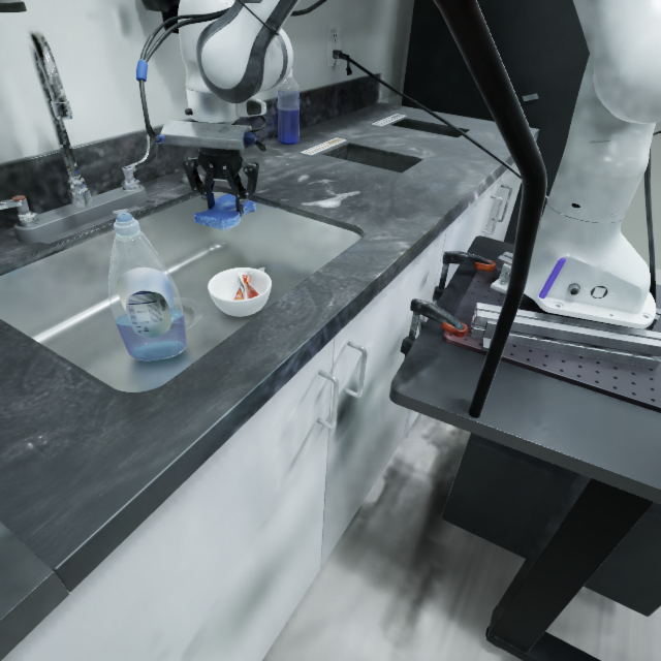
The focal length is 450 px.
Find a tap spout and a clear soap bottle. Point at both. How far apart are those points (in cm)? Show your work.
Tap spout: pixel (53, 97), depth ≈ 61.2 cm
Clear soap bottle: pixel (150, 314), depth ≈ 70.1 cm
Gap across the image ≈ 30.4 cm
Depth gap = 70.1 - 61.2 = 8.9 cm
Straight-line distance = sqrt(gap across the image^2 + depth gap^2) = sqrt(30.4^2 + 8.9^2) = 31.7 cm
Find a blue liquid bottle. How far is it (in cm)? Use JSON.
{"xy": [291, 109], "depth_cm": 120.0}
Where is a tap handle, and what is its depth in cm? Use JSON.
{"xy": [129, 176], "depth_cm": 87.5}
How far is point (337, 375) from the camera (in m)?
0.73
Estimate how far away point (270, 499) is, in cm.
67.6
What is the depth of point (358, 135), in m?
1.36
